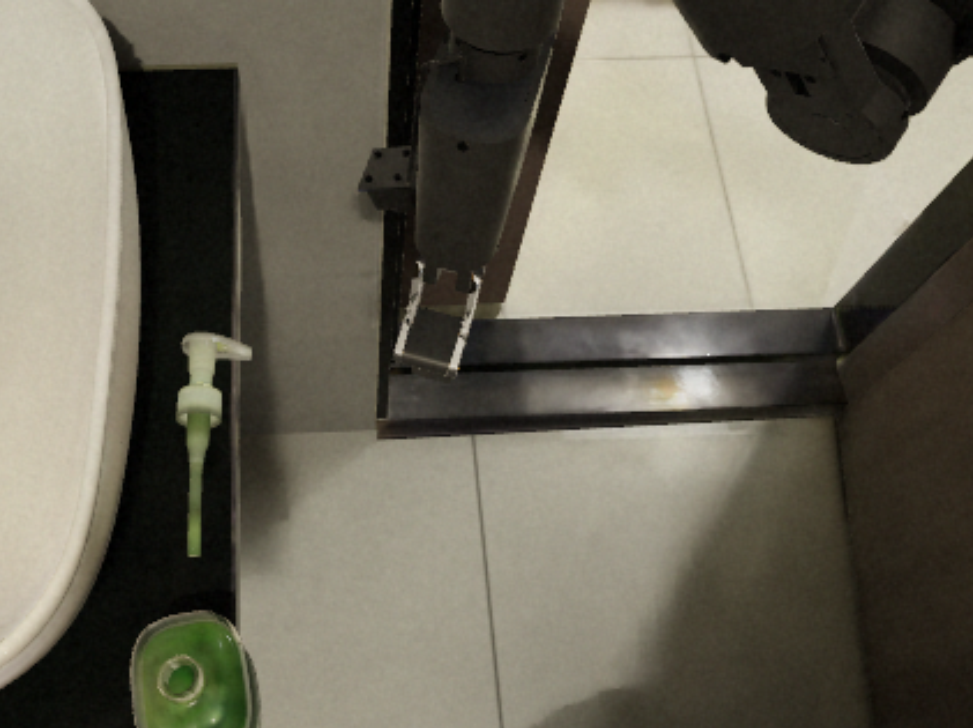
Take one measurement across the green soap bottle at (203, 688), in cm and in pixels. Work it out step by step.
True span ≈ 6.2 cm
Opposite edges: (131, 699), (256, 681)
Span in the image = √((256 - 131)² + (699 - 681)²) = 126 px
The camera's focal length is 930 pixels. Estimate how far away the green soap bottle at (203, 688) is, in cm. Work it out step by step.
Depth = focal length × true span / span in the image = 930 × 6.2 / 126 = 45.8 cm
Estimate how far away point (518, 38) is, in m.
0.343
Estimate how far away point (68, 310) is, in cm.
57.0
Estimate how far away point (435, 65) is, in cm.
36.8
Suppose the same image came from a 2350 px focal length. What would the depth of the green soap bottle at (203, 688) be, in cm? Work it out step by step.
Depth = focal length × true span / span in the image = 2350 × 6.2 / 126 = 115.6 cm
